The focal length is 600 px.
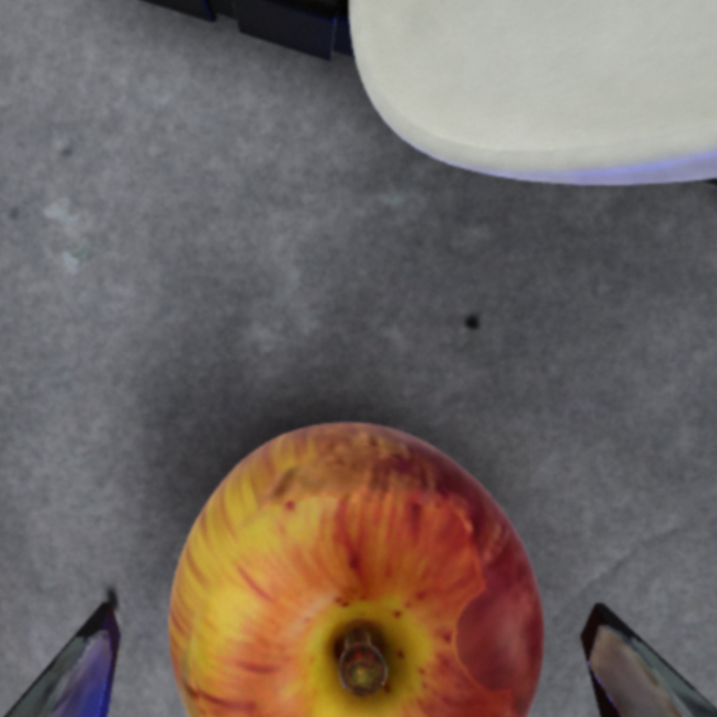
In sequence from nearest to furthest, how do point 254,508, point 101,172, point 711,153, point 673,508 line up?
point 711,153 → point 254,508 → point 101,172 → point 673,508

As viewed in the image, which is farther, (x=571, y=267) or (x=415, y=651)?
(x=571, y=267)

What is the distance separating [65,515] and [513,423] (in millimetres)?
121

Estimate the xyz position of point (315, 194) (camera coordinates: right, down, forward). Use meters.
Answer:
(-0.011, -0.040, 0.151)

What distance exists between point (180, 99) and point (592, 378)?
125 mm

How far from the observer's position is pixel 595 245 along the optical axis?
159mm

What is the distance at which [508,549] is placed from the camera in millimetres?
102

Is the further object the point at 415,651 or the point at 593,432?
the point at 593,432

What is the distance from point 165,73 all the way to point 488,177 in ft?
0.271

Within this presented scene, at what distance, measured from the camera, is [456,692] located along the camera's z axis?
9.6cm

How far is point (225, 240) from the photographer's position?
0.492 ft

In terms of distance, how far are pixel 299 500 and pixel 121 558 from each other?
0.084m

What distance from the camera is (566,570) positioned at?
6.47 inches

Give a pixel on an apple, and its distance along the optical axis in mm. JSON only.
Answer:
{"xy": [423, 592], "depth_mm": 95}

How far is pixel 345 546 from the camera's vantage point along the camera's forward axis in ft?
0.306

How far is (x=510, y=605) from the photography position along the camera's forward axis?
0.099 m

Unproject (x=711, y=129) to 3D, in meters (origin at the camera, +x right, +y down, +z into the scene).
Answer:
(0.023, -0.015, 0.043)

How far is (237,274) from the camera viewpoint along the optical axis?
15.1cm
